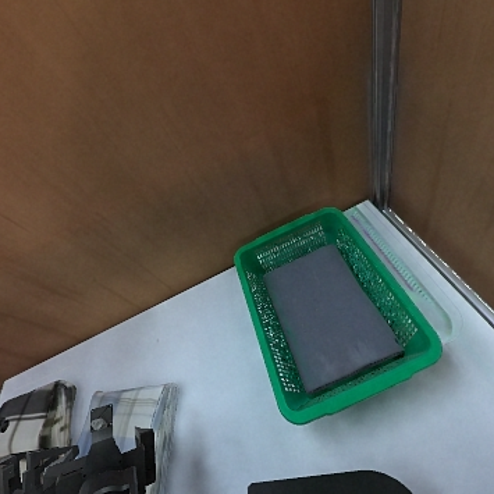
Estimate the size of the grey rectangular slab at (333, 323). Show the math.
Physical span ≈ 25.1 cm
Edge pixels: (302, 256), (356, 374)
Span in the image = √((356 - 302)² + (374 - 256)²) = 130 px
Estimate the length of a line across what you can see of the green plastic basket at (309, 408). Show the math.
Physical span ≈ 34.9 cm
Edge pixels: (288, 223), (370, 397)
Span in the image = √((370 - 288)² + (397 - 223)²) = 192 px
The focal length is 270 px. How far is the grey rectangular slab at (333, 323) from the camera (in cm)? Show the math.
Depth = focal length × physical span / span in the image = 270 × 25.1 / 130 = 52.1 cm
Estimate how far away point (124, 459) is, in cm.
37.3
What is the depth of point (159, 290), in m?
0.708
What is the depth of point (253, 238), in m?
0.698
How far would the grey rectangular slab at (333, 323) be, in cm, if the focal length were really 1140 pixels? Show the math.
Depth = focal length × physical span / span in the image = 1140 × 25.1 / 130 = 220.1 cm
